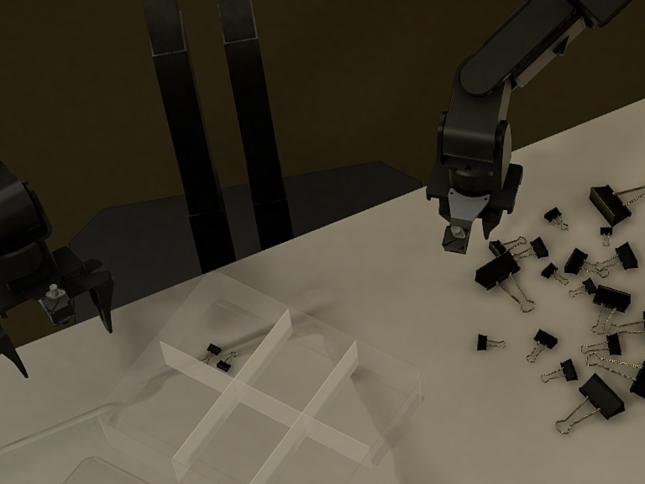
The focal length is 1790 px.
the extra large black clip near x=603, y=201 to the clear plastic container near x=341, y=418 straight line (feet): 1.4
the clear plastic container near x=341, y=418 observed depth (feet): 6.9
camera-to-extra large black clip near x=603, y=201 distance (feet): 7.3
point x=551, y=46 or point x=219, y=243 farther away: point x=219, y=243
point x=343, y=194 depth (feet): 9.9
